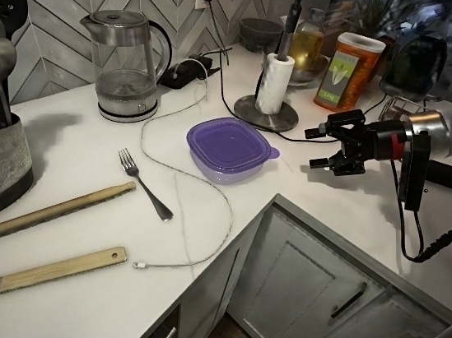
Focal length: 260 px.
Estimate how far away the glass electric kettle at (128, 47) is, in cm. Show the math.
Physical size: about 24.1 cm
Opposite edges: (119, 10), (144, 111)
Size in pixels = sqrt((144 - 119)^2 + (111 - 10)^2) = 104 px
Depth = focal length * physical size / size in pixels = 260 * 24.1 / 104 = 60.2 cm
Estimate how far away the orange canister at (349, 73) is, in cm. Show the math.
Physical size: about 12.5 cm
Opposite edges: (328, 64), (367, 81)
Size in pixels = sqrt((367 - 328)^2 + (81 - 64)^2) = 43 px
Depth = focal length * physical size / size in pixels = 260 * 12.5 / 43 = 75.6 cm
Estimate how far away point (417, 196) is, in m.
0.427
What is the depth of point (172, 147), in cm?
61.8
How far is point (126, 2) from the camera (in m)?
0.746
